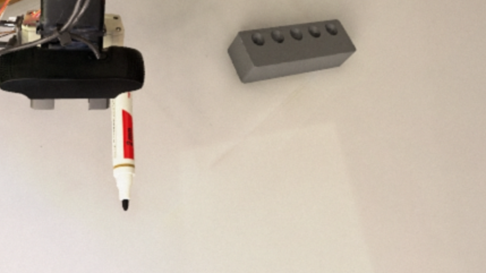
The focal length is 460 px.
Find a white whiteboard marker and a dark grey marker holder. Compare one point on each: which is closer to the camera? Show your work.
White whiteboard marker: pixel (125, 142), depth ≈ 34.9 cm
Dark grey marker holder: pixel (292, 51), depth ≈ 51.4 cm
Compare the depths: 34.9 < 51.4
Closer: white whiteboard marker
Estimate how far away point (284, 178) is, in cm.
46.6
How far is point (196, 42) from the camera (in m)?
0.53
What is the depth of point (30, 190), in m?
0.39
